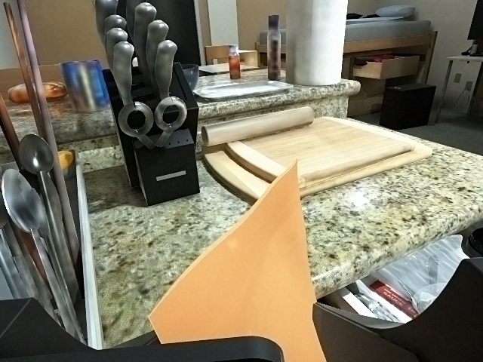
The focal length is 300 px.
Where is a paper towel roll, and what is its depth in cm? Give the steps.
Pixel: (309, 18)
Edge pixels: (286, 42), (344, 43)
Size in the image = √((344 − 286)² + (43 − 42)²) = 58 px
Real size ≈ 15.8 cm
Depth = focal length × real size ÷ size in the image = 300 × 15.8 ÷ 58 = 81.7 cm
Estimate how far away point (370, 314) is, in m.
0.379
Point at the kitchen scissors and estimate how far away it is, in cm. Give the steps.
Pixel: (128, 130)
Edge pixels: (120, 128), (184, 119)
Size in the image = √((184 − 120)² + (128 − 119)²) = 65 px
Real size ≈ 8.9 cm
Depth = focal length × real size ÷ size in the image = 300 × 8.9 ÷ 65 = 41.1 cm
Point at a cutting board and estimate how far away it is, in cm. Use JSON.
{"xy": [326, 147], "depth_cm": 62.4}
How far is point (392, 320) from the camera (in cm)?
42.2
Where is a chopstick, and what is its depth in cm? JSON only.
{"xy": [46, 121], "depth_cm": 27.2}
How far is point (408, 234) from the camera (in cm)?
40.7
